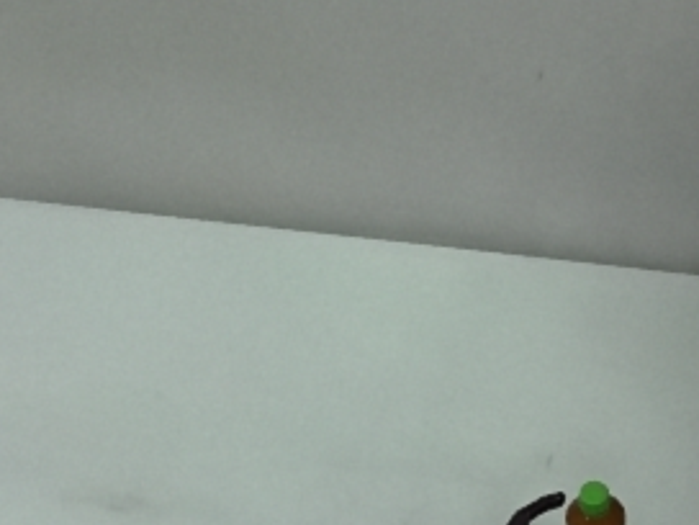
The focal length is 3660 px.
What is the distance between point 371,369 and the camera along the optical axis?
4.066 m

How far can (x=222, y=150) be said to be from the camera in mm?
4141

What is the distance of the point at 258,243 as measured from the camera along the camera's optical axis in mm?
4195

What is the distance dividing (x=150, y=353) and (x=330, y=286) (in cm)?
21.8

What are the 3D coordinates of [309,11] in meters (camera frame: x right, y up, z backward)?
(-0.043, 0.268, -3.927)

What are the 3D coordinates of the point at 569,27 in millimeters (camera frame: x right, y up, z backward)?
(232, 248, -3859)

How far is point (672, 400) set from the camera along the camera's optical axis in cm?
400.5

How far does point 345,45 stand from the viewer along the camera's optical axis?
3957 millimetres

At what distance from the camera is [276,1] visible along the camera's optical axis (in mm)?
3925

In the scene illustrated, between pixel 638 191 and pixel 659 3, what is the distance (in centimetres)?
30.8

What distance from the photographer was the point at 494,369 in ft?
13.294

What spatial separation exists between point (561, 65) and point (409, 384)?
405 millimetres

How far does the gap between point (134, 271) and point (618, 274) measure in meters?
0.550

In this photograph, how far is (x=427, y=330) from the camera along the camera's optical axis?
409.4cm

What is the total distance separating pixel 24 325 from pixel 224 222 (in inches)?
10.59

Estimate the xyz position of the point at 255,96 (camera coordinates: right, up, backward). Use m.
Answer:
(-0.104, 0.183, -4.055)

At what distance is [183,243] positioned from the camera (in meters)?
4.204
